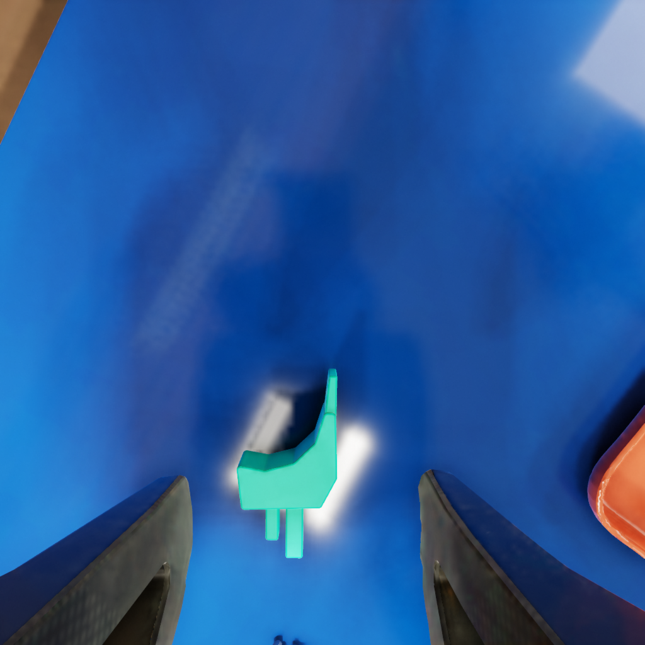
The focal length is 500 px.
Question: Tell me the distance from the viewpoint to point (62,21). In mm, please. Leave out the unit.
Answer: 104

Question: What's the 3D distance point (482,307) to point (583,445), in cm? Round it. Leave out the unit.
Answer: 4

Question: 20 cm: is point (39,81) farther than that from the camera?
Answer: No

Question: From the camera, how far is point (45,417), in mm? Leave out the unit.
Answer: 113

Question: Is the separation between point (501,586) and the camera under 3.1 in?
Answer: Yes

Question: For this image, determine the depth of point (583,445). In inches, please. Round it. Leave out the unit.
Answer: 5

